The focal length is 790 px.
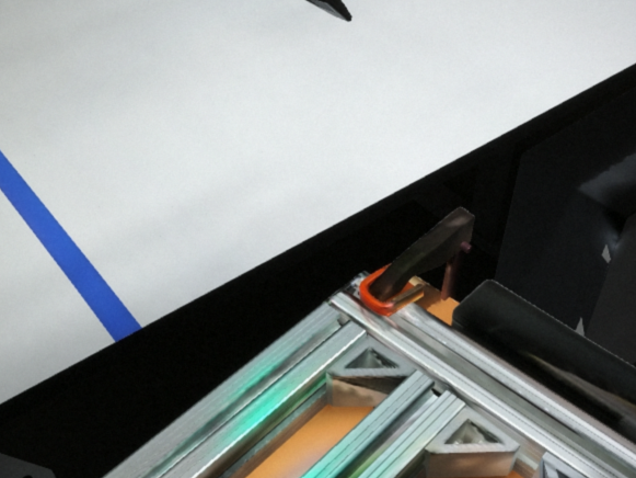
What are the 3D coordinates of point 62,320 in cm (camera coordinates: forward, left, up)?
(63.4, 20.5, -6.6)

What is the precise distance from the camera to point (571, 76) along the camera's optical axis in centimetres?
91.0

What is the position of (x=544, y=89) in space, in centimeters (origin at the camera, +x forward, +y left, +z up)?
(89.0, -25.6, 16.9)

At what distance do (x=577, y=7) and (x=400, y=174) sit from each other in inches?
17.37

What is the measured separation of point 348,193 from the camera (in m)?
0.753

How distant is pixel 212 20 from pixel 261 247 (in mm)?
426

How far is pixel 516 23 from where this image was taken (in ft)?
3.286

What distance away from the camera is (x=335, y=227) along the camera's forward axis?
725mm

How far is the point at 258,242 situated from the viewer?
70.2 centimetres

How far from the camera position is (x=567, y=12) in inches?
40.32

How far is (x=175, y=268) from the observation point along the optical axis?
0.678m

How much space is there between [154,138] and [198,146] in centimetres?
4.9

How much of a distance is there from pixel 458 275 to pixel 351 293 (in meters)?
0.085

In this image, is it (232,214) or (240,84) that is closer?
(232,214)

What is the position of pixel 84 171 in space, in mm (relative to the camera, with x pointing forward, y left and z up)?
(775, 230, 66)

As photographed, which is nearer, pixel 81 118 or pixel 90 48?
pixel 81 118

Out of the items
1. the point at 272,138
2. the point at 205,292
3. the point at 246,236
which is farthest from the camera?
the point at 272,138

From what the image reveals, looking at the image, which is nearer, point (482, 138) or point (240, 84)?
point (482, 138)

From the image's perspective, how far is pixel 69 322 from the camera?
0.633 m

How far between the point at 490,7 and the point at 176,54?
41.6cm

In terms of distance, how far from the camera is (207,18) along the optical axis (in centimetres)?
100.6

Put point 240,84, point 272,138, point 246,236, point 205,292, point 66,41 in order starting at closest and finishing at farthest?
point 205,292
point 246,236
point 272,138
point 240,84
point 66,41

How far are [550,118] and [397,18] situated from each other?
0.834ft
